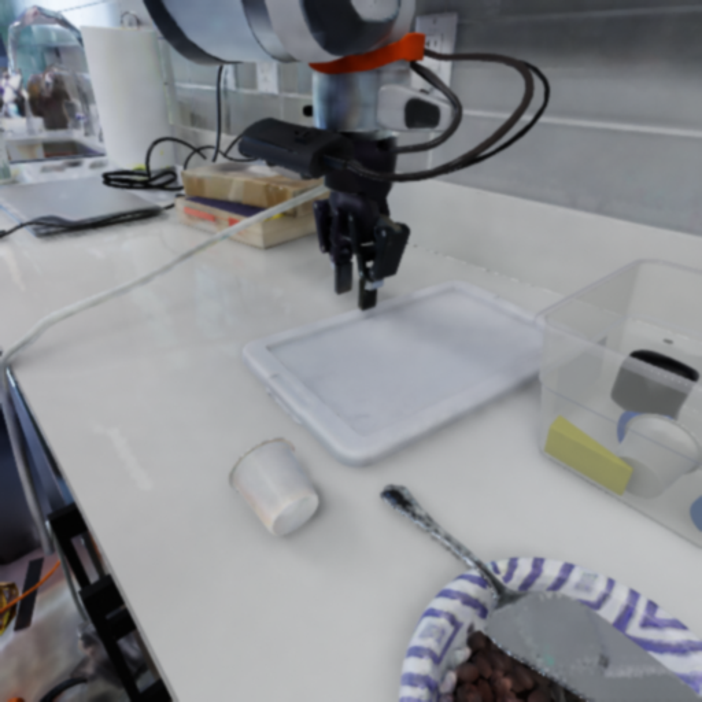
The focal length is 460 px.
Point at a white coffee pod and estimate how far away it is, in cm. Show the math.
Pixel: (285, 502)
Opposite edges: (248, 449), (308, 518)
Apparent size = √((308 - 248)² + (518 - 449)²) = 91 px
Actual size ≈ 6.0 cm
Depth = focal length × actual size / apparent size = 460 × 6.0 / 91 = 30.3 cm
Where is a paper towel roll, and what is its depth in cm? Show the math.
Pixel: (141, 84)
Opposite edges: (94, 99), (164, 84)
Apparent size = √((164 - 94)² + (99 - 84)²) = 72 px
Actual size ≈ 18.3 cm
Depth = focal length × actual size / apparent size = 460 × 18.3 / 72 = 116.9 cm
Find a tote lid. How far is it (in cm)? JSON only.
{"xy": [380, 358], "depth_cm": 47.0}
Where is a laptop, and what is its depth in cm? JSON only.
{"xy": [21, 203], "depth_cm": 92.2}
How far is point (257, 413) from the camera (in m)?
0.404
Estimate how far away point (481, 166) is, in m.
0.675
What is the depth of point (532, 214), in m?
0.624
